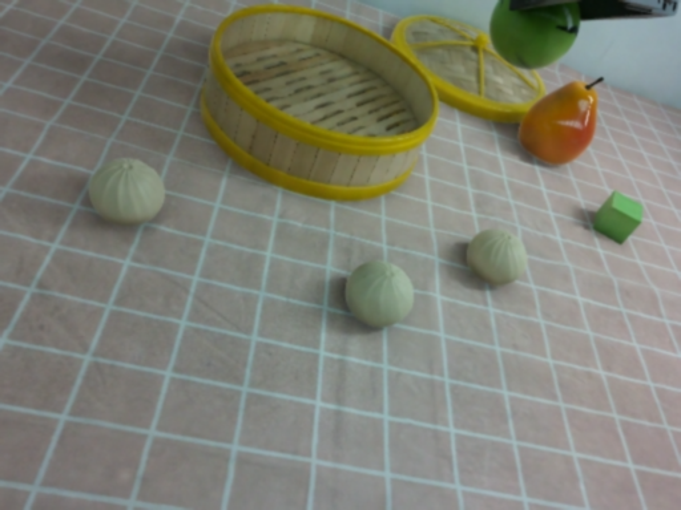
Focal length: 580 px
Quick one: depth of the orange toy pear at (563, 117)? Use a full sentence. Relative to the camera, the orange toy pear at (563, 117) sits at a depth of 0.635 m.
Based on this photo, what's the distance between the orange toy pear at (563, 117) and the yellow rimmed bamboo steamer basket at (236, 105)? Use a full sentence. Taking depth into account, the orange toy pear at (563, 117) and the yellow rimmed bamboo steamer basket at (236, 105) are 0.368 m apart.
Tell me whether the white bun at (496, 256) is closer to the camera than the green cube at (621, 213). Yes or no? Yes.
